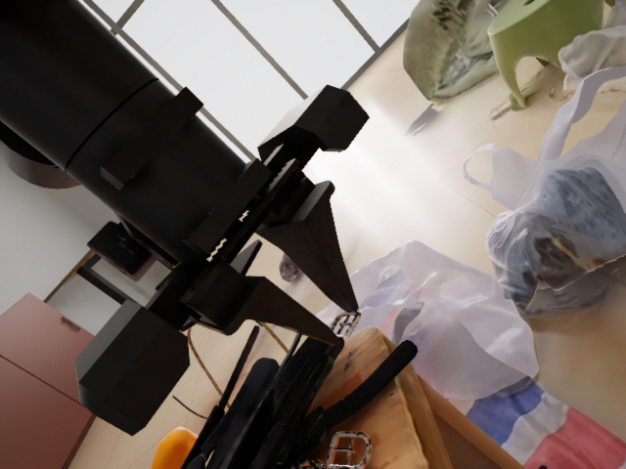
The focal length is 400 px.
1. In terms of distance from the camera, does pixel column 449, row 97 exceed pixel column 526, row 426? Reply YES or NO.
YES.
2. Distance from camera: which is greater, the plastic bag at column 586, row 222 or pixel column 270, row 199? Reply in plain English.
Between pixel column 270, row 199 and the plastic bag at column 586, row 222, the one that lies farther from the camera is the plastic bag at column 586, row 222.
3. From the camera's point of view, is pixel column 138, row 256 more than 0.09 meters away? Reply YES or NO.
YES.
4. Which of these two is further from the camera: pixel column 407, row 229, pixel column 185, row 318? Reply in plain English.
Measured from the camera, the farther of pixel column 407, row 229 and pixel column 185, row 318 is pixel column 407, row 229.
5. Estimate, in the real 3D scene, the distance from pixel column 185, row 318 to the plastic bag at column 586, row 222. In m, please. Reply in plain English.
The distance of pixel column 185, row 318 from the plastic bag at column 586, row 222 is about 0.585 meters.
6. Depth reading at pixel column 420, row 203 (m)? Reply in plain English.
The range from the camera to pixel column 420, row 203 is 1.230 meters.
